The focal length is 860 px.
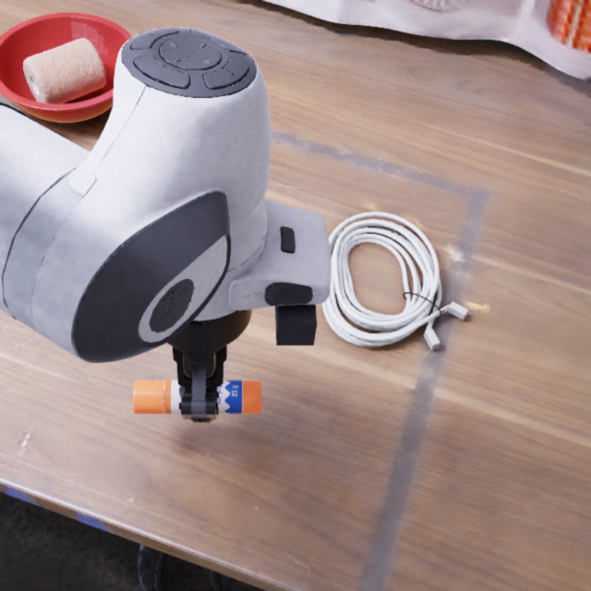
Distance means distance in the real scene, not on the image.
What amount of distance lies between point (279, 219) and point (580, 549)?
395 millimetres

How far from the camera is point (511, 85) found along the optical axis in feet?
3.506

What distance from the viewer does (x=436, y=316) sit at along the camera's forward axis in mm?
839

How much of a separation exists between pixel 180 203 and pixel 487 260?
1.763ft

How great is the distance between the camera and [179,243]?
42.3cm

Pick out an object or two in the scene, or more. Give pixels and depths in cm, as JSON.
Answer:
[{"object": "coiled cord", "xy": [350, 334], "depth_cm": 82.3}, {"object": "tan bandage roll", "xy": [70, 60], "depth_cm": 95.5}]

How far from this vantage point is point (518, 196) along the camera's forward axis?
0.959 meters

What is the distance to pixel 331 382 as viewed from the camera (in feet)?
2.635

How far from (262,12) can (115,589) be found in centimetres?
101.6

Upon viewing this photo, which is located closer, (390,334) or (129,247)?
(129,247)

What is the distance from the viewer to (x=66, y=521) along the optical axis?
62.89 inches

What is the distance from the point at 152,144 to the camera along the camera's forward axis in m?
0.418

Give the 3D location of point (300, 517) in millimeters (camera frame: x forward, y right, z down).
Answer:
(725, 4, 186)

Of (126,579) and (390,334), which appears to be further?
(126,579)

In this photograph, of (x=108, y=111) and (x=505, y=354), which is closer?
(x=505, y=354)

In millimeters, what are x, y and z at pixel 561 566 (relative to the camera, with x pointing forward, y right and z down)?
(715, 220, 224)

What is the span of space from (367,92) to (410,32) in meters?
0.103

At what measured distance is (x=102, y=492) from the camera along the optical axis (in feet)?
2.383
